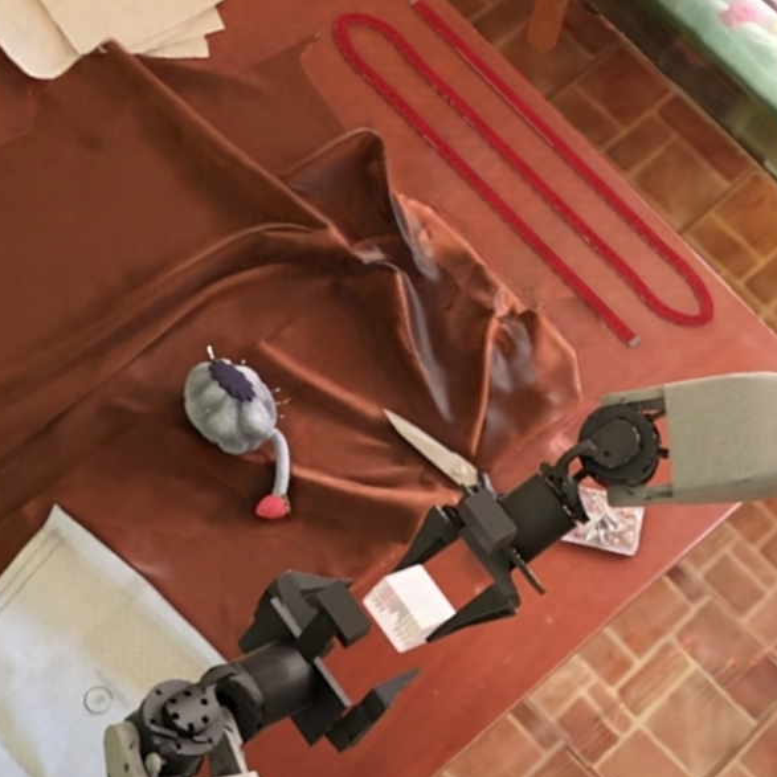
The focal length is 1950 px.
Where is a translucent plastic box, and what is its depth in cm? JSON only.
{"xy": [409, 589], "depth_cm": 157.9}
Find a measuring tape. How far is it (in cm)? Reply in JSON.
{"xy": [526, 232], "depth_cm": 200.3}
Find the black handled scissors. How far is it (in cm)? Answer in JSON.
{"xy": [432, 446], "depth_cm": 187.5}
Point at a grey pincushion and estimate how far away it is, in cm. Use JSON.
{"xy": [215, 400], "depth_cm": 178.4}
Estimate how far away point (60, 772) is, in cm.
169.1
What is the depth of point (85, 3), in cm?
201.4
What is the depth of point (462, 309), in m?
1.954
